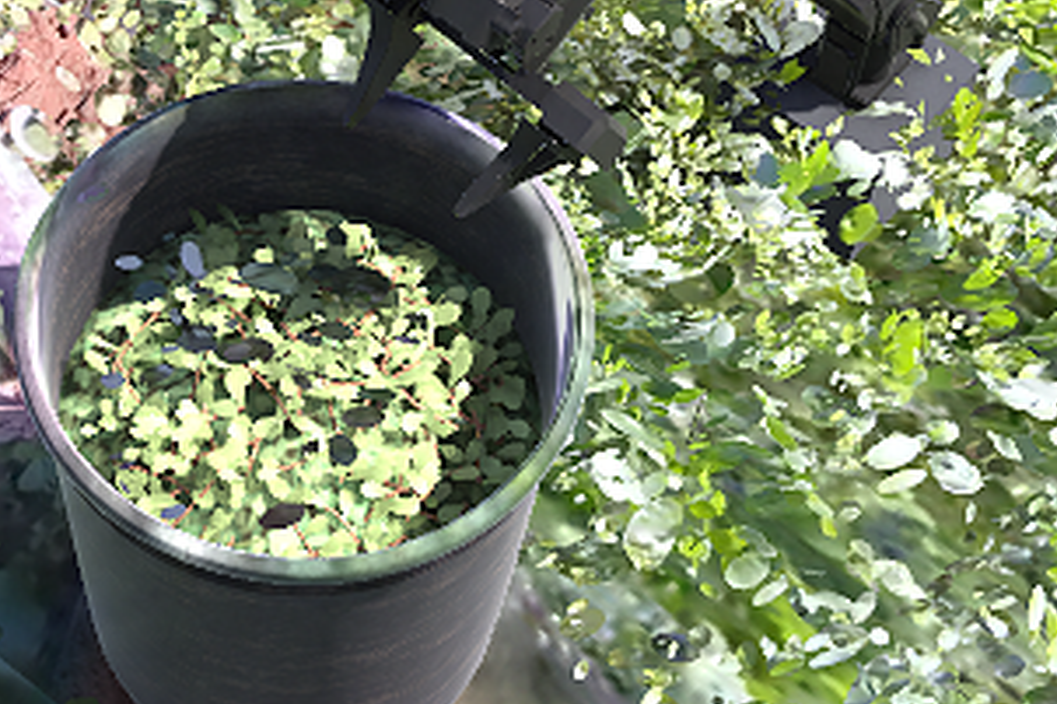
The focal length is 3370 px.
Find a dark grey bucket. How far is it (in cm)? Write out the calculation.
Pixel: (334, 544)
Opposite edges: (14, 308), (531, 512)
Span in pixels = √((531 − 14)² + (512 − 308)²) = 556 px
Real span ≈ 32.9 cm
Distance = focal length × real span ÷ span in pixels = 3370 × 32.9 ÷ 556 = 199.4 cm
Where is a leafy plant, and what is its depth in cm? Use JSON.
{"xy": [771, 190], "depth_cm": 244.2}
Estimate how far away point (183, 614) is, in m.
2.03
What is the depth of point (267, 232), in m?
2.14
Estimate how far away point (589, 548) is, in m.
2.27
